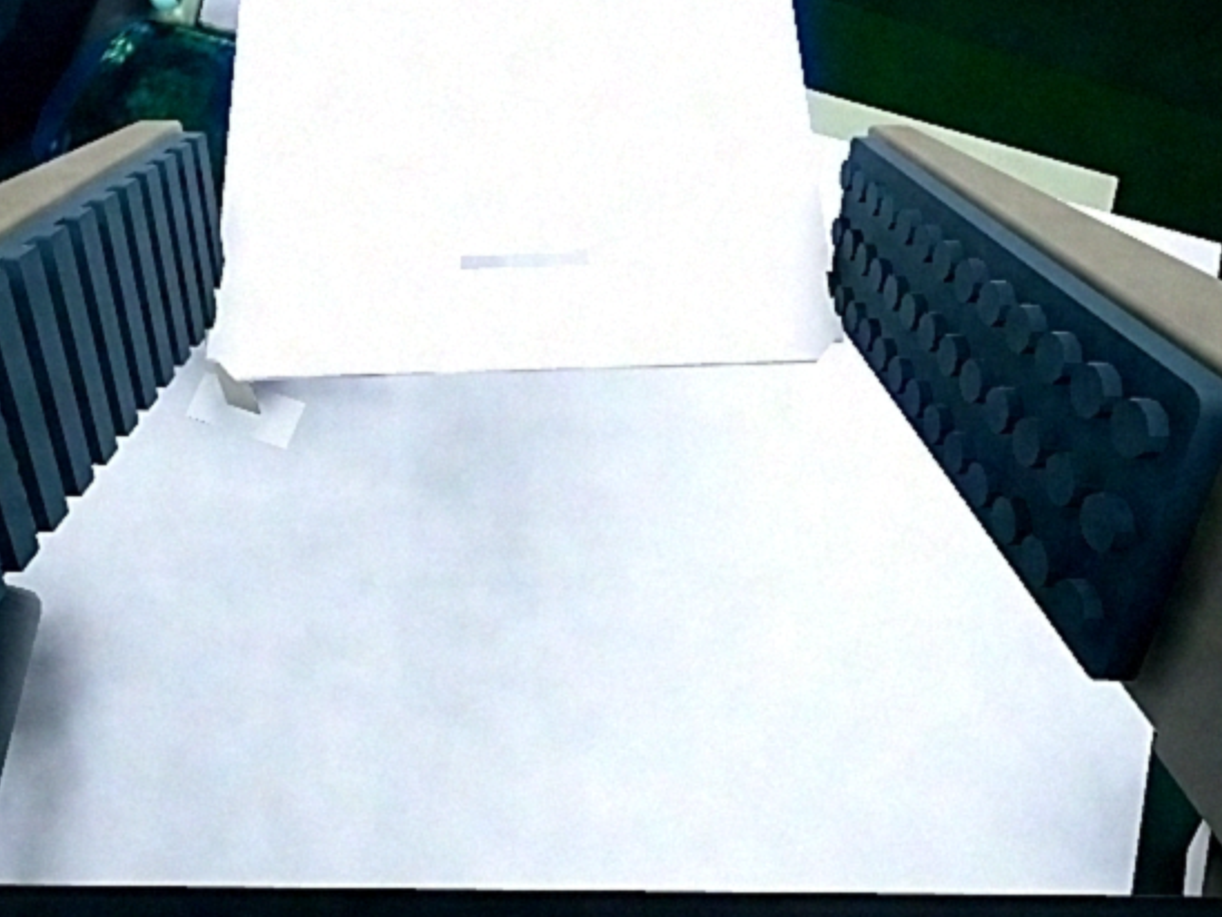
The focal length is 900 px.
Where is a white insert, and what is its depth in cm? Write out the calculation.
Position in the image: (675, 139)
Edge pixels: (231, 93), (803, 75)
Size in pixels = √((803 − 231)² + (93 − 75)²) = 572 px
Physical size ≈ 6.6 cm
Depth = focal length × physical size / size in pixels = 900 × 6.6 / 572 = 10.4 cm
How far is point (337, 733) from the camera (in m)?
0.177
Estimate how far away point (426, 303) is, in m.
0.095
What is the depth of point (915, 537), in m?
0.188
